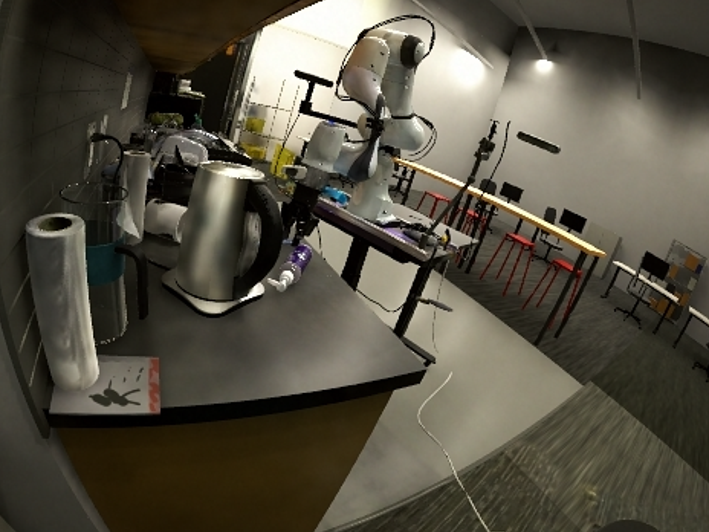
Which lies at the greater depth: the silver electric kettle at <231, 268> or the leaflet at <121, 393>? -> silver electric kettle
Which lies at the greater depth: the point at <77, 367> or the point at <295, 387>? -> point at <295, 387>
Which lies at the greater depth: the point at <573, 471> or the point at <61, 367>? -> point at <573, 471>
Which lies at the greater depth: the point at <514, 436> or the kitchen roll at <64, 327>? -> point at <514, 436>
